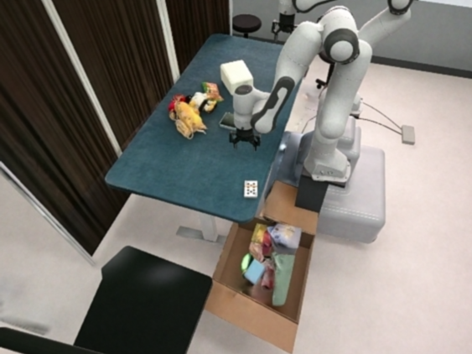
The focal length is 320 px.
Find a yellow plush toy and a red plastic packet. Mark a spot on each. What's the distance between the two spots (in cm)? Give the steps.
Yellow plush toy: pixel (192, 122), depth ≈ 161.8 cm
Red plastic packet: pixel (267, 286), depth ≈ 157.3 cm
Offset in the image plane ≈ 90.0 cm
Depth offset = 161.8 - 157.3 = 4.5 cm
Distance = √(offset in the image plane² + depth offset²) = √(90.0² + 4.5²) = 90.1 cm
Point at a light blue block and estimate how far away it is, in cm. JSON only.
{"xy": [251, 273], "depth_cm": 155.8}
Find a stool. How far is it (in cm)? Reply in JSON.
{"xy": [247, 24], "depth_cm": 292.3}
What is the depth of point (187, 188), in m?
1.446
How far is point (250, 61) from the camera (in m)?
2.081
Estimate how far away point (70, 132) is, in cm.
155.6
